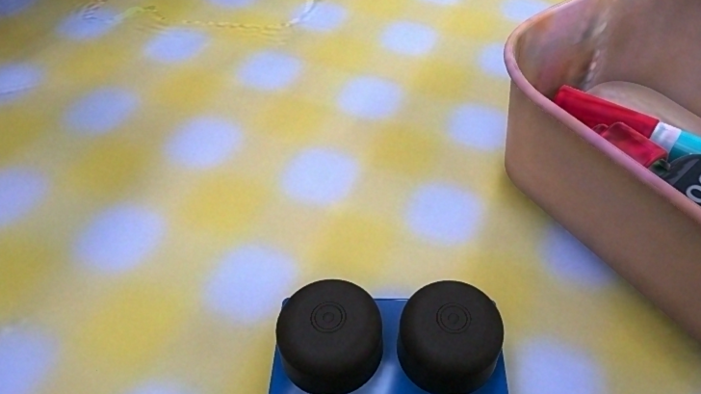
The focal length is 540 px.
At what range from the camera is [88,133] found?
9.63 inches

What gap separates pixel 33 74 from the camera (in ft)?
0.896

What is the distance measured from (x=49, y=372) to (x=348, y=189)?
0.116 m

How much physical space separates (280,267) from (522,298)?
0.283 ft

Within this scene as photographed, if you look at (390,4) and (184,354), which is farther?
(390,4)

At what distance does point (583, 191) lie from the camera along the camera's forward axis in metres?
0.179

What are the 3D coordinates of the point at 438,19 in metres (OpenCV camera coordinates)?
(0.050, -0.100, 0.301)

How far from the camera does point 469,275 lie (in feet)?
0.620

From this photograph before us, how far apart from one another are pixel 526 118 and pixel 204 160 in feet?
0.433

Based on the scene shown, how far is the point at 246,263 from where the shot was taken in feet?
0.645

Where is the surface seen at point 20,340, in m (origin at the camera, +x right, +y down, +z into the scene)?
(-0.103, 0.045, 0.181)

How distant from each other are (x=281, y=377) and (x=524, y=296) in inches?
3.48

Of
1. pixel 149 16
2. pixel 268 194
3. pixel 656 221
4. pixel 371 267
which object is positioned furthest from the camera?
pixel 149 16

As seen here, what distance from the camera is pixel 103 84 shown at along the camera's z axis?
0.877 feet

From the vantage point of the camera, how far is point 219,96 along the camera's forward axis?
259mm

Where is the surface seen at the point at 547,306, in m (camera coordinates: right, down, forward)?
(0.068, 0.038, 0.179)

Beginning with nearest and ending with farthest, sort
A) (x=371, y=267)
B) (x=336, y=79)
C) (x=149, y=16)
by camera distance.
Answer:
(x=371, y=267)
(x=336, y=79)
(x=149, y=16)

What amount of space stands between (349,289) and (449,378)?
3.5 cm

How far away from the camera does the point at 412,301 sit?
14.2 centimetres

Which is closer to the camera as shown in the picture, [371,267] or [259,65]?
[371,267]

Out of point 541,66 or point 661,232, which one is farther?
point 541,66

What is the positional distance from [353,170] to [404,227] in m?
0.036

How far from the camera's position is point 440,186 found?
0.218 metres
